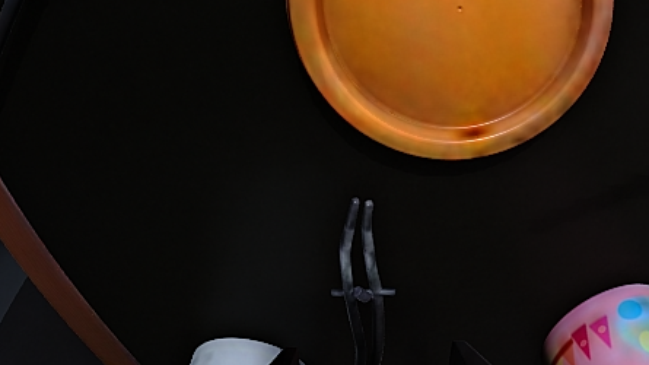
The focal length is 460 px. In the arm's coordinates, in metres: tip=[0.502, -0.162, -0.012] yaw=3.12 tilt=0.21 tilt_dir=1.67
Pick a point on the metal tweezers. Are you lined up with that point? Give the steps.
Metal tweezers: pixel (375, 297)
Where the gripper would land: (368, 253)
Error right in the picture ≈ 0.002 m
Error up in the picture ≈ -0.022 m
Picture right, in the arm's axes = (cos(yaw), sin(yaw)) = (cos(3.12), sin(3.12)) = (-1.000, 0.022)
Picture up, in the arm's axes = (-sin(yaw), cos(yaw)) = (-0.022, -1.000)
Move = error right × picture right + error up × picture up = 0.002 × (-1.000, 0.022) + (-0.022) × (-0.022, -1.000) = (-0.002, 0.022) m
Goal = tip + move = (0.502, -0.162) + (-0.002, 0.022) = (0.500, -0.140) m
Length of the move = √((-0.002)² + 0.022²) = 0.022 m
Lined up (within 0.02 m)? 0.022 ≥ 0.02, so no
